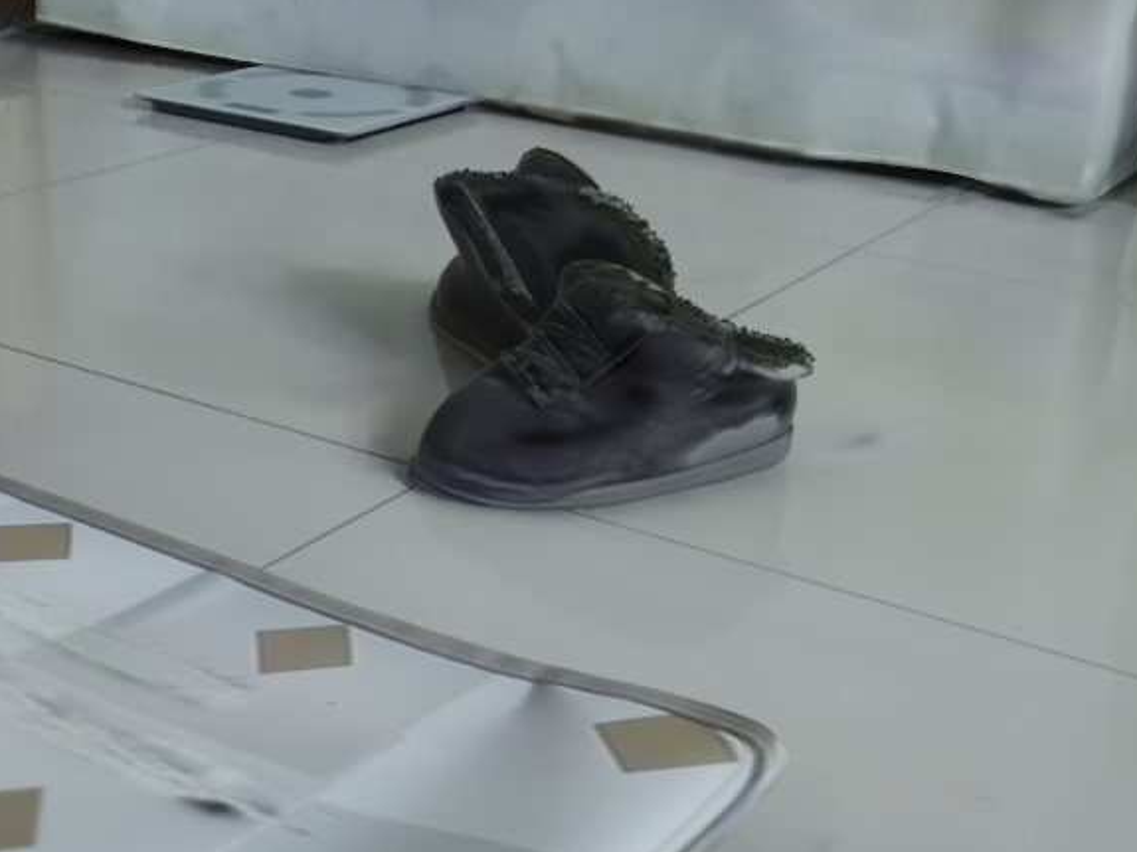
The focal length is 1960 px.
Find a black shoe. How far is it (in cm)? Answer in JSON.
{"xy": [667, 412], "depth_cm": 104.0}
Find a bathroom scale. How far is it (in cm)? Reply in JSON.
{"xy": [224, 97], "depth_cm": 192.2}
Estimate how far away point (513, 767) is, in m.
0.740
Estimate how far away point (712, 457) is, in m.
1.062
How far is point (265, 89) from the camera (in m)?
1.967
